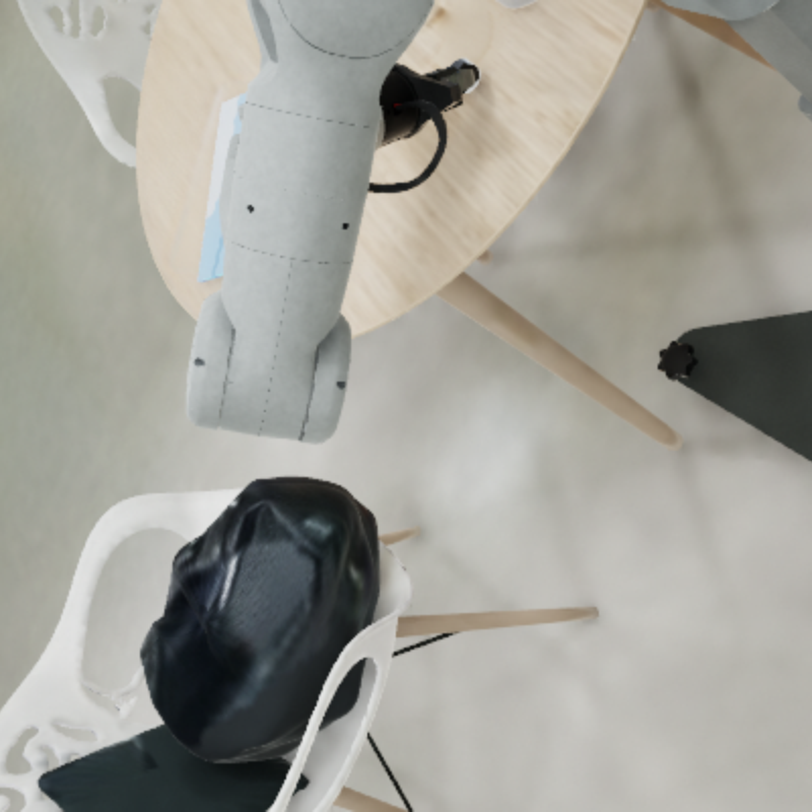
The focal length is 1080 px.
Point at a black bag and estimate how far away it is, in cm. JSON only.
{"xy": [260, 630], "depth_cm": 148.6}
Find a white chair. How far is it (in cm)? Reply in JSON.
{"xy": [59, 660], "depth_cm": 175.2}
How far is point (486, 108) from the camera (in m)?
1.169
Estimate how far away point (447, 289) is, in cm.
141.6
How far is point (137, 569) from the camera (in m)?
2.853
